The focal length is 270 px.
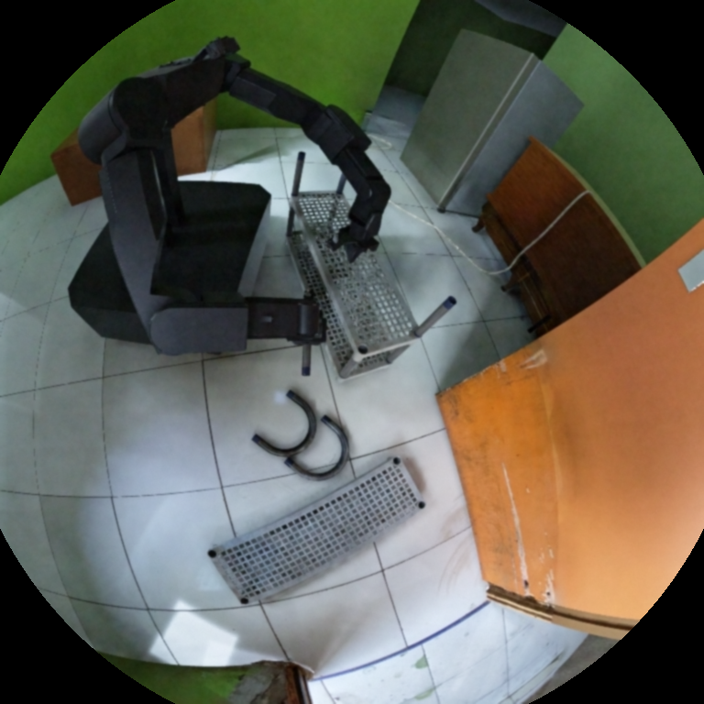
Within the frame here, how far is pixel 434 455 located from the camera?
87.3 cm

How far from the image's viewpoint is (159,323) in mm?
337

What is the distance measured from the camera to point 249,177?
1184 millimetres

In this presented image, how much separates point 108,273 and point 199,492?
70.5 cm

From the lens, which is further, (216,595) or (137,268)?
(216,595)

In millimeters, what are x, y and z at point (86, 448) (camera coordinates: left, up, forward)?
(872, -318, 545)

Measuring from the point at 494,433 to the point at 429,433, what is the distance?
259 millimetres

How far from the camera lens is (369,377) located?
3.031 feet

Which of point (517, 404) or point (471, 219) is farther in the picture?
point (471, 219)

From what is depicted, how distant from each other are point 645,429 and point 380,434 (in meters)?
0.748

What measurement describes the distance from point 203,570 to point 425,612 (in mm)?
760

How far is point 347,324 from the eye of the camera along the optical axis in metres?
0.687

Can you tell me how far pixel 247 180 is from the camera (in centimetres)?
117.0

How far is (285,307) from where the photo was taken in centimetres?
48.9

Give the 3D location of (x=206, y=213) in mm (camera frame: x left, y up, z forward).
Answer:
(477, 456, 722)

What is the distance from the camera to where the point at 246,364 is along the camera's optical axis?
82.5 cm

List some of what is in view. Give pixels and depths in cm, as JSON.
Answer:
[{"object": "grey pole", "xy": [451, 301], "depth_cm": 59.6}, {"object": "grey grid shelf", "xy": [239, 540], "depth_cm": 57.6}]

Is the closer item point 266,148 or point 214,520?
point 214,520
